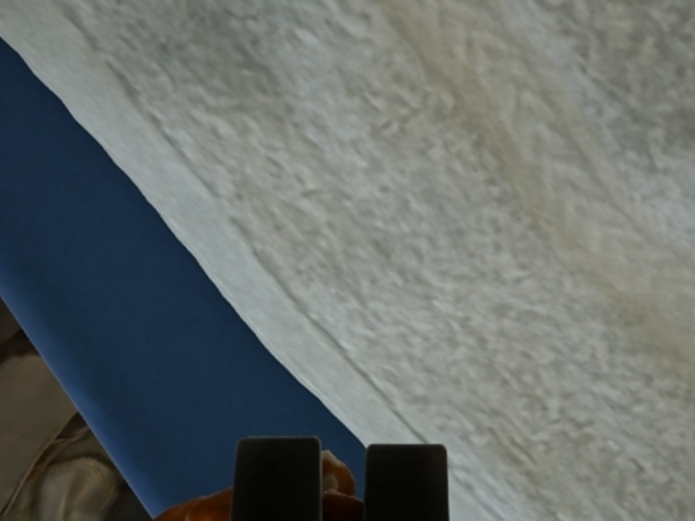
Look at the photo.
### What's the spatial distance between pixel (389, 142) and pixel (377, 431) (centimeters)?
5.9

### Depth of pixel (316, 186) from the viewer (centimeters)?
20.6

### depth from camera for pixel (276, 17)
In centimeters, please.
19.2

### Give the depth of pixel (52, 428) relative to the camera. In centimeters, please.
102.2

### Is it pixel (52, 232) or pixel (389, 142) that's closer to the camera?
pixel (389, 142)

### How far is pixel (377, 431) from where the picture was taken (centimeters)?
23.3

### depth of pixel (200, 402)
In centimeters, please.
24.9

